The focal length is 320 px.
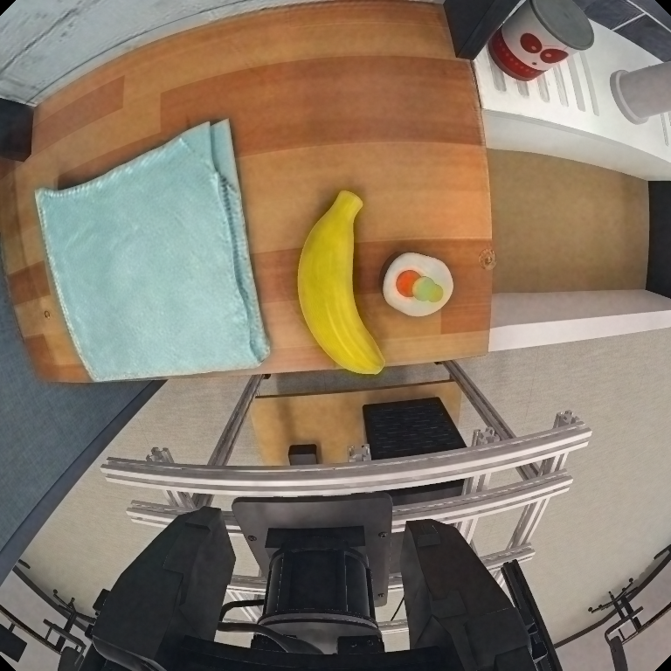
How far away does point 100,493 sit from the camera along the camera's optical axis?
982 mm

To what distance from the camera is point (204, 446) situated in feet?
2.852

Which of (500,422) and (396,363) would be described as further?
(500,422)

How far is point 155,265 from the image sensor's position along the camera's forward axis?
168 millimetres

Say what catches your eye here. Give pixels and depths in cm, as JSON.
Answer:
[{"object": "light blue towel", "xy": [181, 264], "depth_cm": 16.9}, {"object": "yellow banana", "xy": [331, 279], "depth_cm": 15.5}]

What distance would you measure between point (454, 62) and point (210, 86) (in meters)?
0.151

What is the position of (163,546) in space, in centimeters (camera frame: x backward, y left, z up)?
(-5.7, 4.1, -5.0)

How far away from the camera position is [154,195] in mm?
154

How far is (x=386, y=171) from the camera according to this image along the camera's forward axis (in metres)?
0.163

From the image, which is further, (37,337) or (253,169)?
(37,337)

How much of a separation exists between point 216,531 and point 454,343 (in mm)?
175

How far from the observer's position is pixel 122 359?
0.618 ft

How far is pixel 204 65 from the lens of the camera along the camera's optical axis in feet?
0.448

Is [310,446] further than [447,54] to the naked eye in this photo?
Yes

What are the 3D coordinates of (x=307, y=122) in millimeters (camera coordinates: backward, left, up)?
(-154, 16, 121)

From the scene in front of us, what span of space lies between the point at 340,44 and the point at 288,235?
0.418ft

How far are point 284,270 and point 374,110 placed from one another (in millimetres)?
109

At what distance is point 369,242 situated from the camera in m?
0.177
